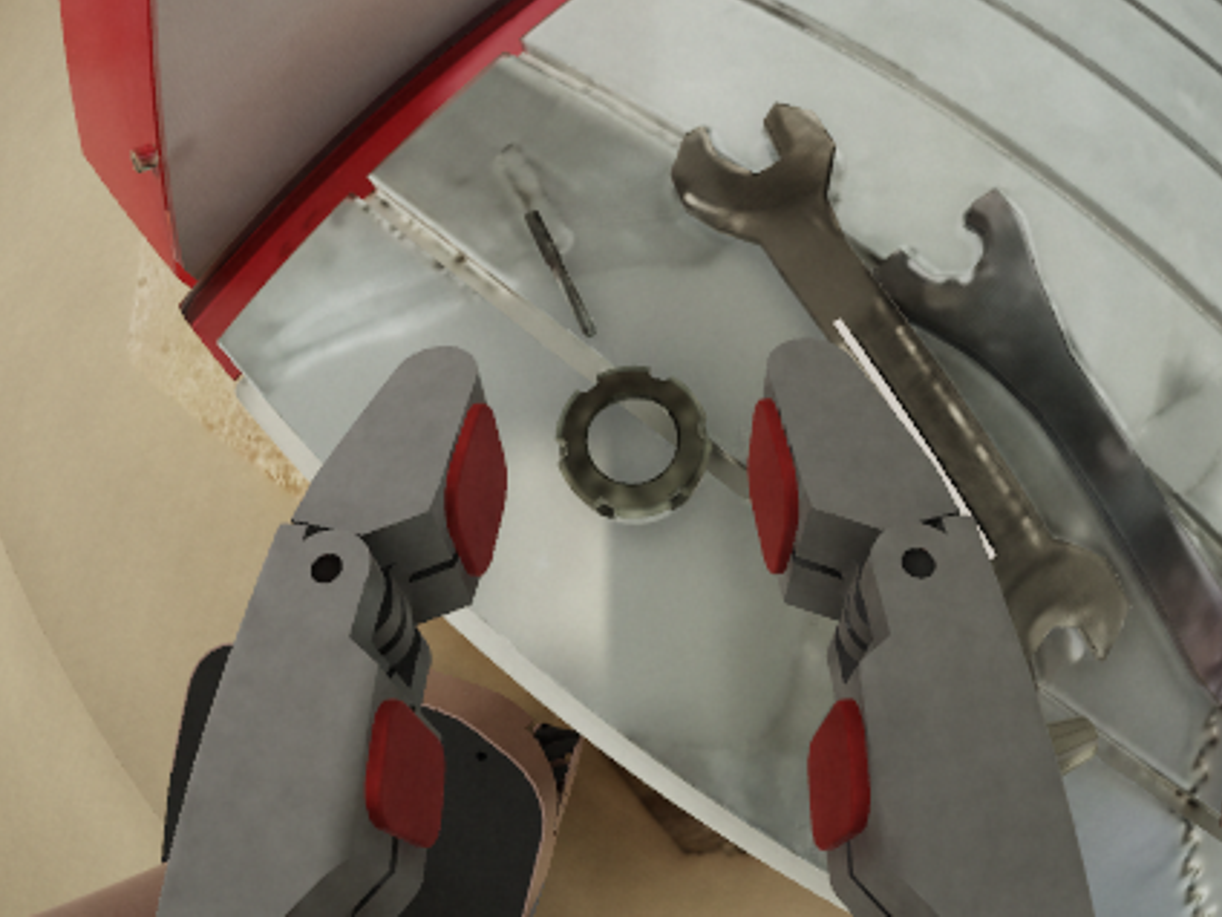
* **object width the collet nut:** 43mm.
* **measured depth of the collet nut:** 180mm.
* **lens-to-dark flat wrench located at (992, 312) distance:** 211mm.
